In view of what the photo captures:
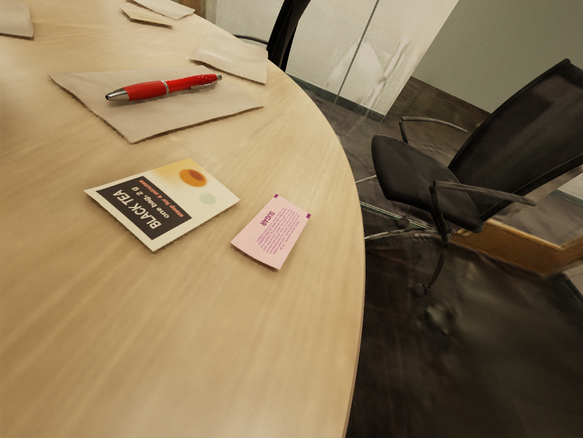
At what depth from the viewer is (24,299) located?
9.3 centimetres

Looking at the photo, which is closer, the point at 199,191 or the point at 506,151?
the point at 199,191

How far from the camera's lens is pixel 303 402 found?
0.331 feet

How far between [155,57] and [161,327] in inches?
12.74

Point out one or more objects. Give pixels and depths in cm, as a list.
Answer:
- small tan packet [152, 18]: 34.2 cm
- pink packet [278, 228]: 15.5 cm
- chair [547, 121]: 75.7 cm
- red pen [127, 93]: 18.6 cm

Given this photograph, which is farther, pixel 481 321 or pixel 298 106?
pixel 481 321

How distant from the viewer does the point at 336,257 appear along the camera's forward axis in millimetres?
162

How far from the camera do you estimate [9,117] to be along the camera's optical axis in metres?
0.149

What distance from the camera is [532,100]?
2.699 feet

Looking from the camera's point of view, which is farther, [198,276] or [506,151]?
[506,151]

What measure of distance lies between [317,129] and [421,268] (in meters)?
1.263

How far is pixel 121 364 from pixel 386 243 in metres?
1.367

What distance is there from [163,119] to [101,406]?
0.659 feet

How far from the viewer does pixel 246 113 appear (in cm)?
25.7

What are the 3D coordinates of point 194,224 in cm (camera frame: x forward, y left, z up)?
(13.7, 6.1, -0.4)

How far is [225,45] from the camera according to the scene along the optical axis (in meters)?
0.379

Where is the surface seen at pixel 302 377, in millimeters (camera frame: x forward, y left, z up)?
(107, -5, -77)

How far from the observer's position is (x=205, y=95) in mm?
247
